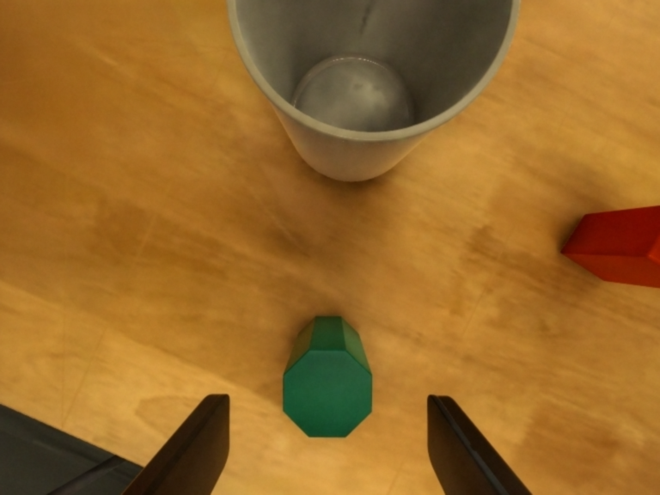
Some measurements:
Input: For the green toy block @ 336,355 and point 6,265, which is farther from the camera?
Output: Point 6,265.
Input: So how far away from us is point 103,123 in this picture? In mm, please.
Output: Approximately 115 mm.
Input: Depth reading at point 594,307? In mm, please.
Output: Approximately 117 mm.
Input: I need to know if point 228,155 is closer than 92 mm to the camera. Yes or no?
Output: No.
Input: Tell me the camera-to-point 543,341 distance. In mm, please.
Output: Approximately 117 mm.
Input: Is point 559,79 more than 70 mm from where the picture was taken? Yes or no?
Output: Yes.
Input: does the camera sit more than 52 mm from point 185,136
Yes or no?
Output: Yes.
